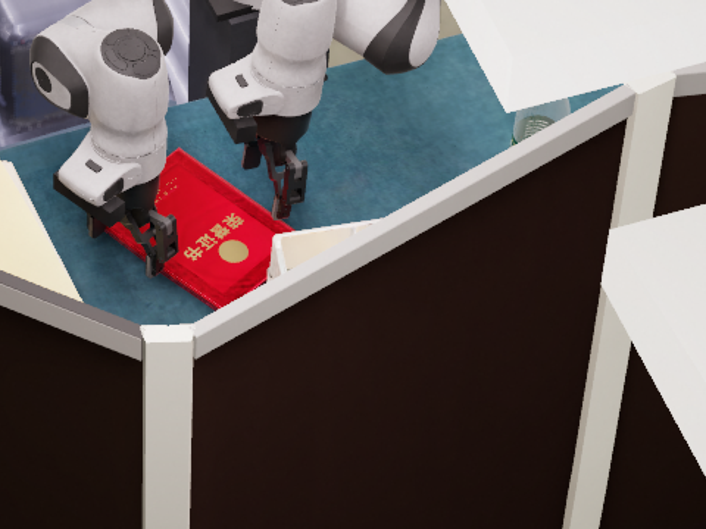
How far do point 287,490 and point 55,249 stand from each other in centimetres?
113.5

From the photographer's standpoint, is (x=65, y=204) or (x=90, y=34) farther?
(x=65, y=204)

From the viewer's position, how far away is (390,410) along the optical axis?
10.877 ft

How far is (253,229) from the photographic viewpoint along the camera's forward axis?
4.36 meters

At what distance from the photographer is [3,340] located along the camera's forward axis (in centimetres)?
308.5

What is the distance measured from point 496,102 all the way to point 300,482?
1.33 metres

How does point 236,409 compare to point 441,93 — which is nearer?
point 236,409

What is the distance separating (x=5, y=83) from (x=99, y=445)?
60.47 inches

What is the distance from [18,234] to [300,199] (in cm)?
34.5

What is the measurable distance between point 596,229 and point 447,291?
0.550 ft

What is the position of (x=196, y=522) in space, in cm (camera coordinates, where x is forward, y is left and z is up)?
(319.1, 13.8, -22.7)

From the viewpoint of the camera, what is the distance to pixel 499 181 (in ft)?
10.24

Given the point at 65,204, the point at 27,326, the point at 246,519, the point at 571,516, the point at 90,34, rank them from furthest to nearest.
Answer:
the point at 65,204, the point at 90,34, the point at 571,516, the point at 246,519, the point at 27,326

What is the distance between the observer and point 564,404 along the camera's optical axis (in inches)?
138.11

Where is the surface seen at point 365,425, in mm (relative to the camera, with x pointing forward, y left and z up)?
(3298, -11, -146)

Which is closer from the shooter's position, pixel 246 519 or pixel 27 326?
pixel 27 326

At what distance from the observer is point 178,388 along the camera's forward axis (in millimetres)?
3018

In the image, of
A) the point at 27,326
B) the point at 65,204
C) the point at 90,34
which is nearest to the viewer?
the point at 27,326

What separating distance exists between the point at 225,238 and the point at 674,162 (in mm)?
1160

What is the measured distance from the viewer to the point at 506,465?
352.4cm

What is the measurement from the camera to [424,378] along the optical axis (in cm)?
331.5

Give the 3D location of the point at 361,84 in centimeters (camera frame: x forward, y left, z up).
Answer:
(453.9, -1.0, 22.5)

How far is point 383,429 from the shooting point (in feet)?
10.92
